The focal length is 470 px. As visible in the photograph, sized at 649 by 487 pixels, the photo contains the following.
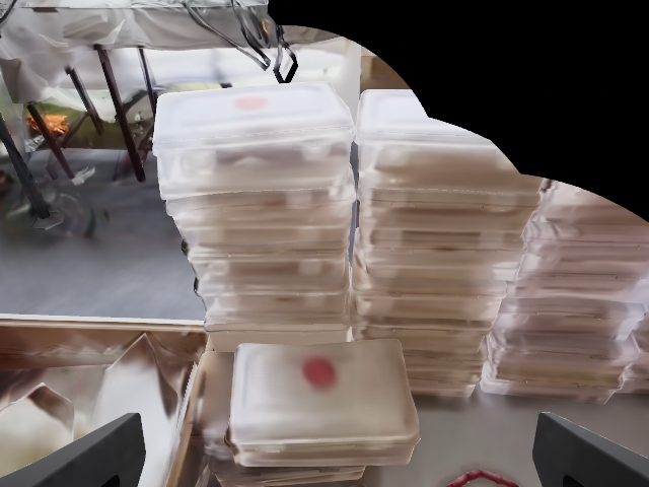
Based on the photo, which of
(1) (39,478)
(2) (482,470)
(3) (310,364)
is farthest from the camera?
(2) (482,470)

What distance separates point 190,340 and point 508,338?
0.247 meters

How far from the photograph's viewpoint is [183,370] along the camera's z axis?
0.365m

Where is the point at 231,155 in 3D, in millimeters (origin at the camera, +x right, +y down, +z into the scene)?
(-48, -45, 243)

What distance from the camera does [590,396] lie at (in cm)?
38.1

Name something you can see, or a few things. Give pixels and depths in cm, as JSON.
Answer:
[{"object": "translucent box", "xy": [344, 421], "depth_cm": 26.6}]

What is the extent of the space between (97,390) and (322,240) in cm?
21.1

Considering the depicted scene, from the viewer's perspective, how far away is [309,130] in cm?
23.9

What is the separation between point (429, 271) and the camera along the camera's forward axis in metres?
0.301

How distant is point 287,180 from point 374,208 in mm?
55

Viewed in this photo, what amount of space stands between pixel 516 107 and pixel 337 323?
0.320 meters

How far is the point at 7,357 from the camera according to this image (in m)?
0.407

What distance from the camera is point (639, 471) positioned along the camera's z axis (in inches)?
3.24

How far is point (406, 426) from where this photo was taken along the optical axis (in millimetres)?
262

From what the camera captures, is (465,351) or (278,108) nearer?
(278,108)

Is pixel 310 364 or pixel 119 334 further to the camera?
pixel 119 334

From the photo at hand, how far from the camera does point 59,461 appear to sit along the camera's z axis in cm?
8.7

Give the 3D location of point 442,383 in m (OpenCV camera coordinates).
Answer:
(0.094, 0.111, 0.376)
